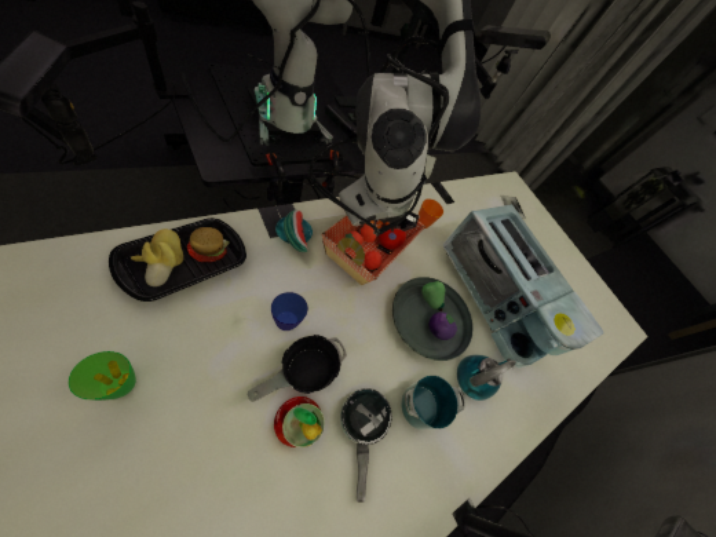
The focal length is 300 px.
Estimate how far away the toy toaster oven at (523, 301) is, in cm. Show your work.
Real size ~ 44.1 cm
Endpoints: (465, 219), (560, 354)
Size in the image = sqrt((560 - 465)**2 + (354 - 219)**2) = 165 px
Distance from the camera = focal length * real size / size in the image = 300 * 44.1 / 165 = 80.2 cm
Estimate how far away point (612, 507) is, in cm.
110.3
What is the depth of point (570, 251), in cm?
130.9
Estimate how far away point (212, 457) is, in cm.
55.4
